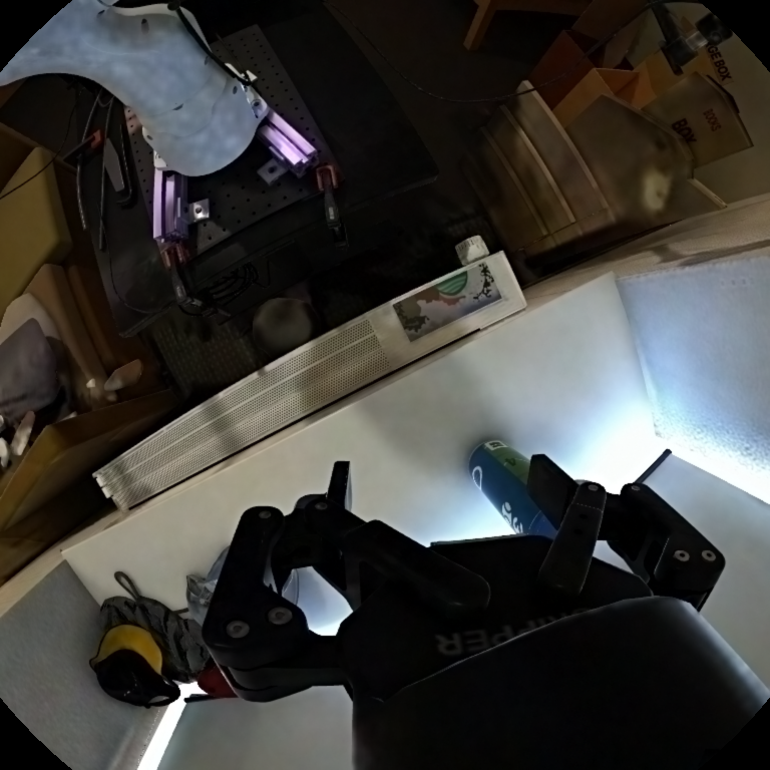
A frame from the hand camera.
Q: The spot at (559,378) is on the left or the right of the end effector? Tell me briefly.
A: The spot at (559,378)? right.
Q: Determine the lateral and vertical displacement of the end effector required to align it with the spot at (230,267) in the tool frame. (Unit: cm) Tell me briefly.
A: The offset is 24.9cm left and 15.3cm up.
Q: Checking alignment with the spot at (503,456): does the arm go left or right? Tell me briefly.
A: It's right for the spot at (503,456).
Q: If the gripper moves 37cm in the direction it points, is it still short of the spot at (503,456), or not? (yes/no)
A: no
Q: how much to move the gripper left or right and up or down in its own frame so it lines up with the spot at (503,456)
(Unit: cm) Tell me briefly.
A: It's 12.5cm right and 9.3cm down.
